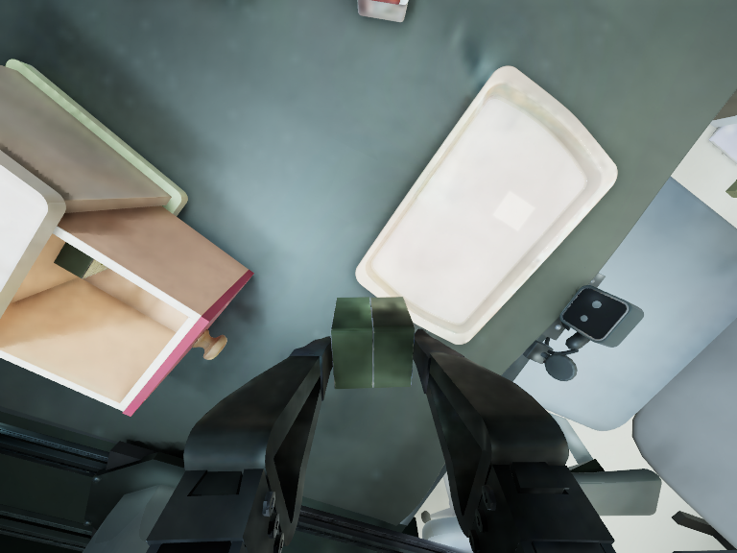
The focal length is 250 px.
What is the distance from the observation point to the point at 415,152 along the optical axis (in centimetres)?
22.6

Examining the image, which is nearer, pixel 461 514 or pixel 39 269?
pixel 461 514

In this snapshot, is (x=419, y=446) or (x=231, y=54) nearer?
(x=231, y=54)

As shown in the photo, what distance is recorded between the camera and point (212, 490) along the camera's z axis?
0.061 metres

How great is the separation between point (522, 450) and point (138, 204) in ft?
0.901

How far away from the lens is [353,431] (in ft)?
1.070

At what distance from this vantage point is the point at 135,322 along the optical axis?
247 millimetres

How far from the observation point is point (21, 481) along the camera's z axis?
1.136 ft

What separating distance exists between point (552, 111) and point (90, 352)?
421mm

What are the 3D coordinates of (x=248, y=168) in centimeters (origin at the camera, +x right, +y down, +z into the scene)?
(-10.8, -9.7, 22.8)

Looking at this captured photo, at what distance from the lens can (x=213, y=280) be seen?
0.205 meters

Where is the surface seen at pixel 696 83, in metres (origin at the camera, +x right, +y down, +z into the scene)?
(0.274, -0.162, 0.213)

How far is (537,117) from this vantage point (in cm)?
21.5

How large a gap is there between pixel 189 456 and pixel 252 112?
0.243 m

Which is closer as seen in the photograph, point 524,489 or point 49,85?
point 524,489

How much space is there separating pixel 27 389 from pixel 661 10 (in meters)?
0.720

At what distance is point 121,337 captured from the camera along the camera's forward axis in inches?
9.00
